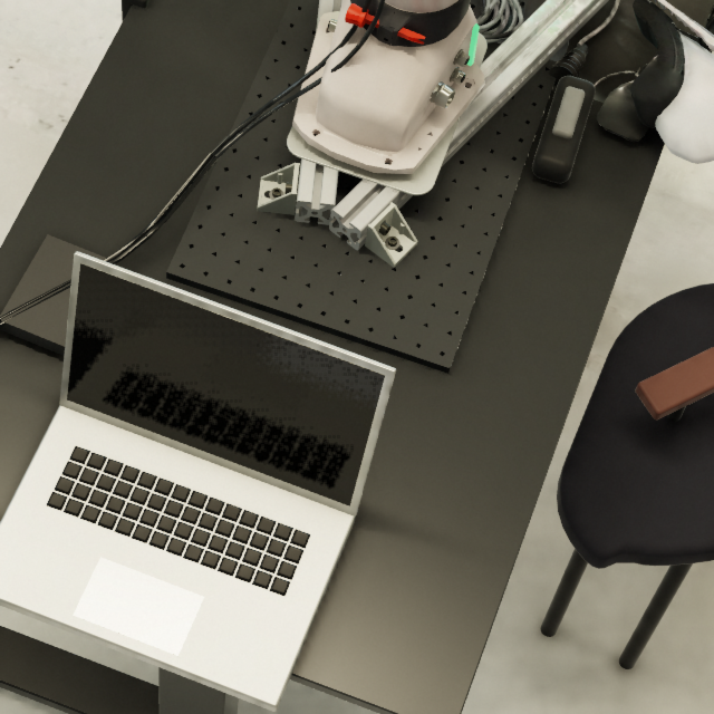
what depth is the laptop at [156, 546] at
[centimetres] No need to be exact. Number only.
193
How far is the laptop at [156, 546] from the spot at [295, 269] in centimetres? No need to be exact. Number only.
34
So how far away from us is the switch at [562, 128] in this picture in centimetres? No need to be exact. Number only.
217
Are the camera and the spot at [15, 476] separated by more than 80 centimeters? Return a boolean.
True
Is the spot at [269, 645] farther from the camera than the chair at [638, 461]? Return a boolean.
False
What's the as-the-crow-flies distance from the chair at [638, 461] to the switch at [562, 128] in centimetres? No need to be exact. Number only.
40
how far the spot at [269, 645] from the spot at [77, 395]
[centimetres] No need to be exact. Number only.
31
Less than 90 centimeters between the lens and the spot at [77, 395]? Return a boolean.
False
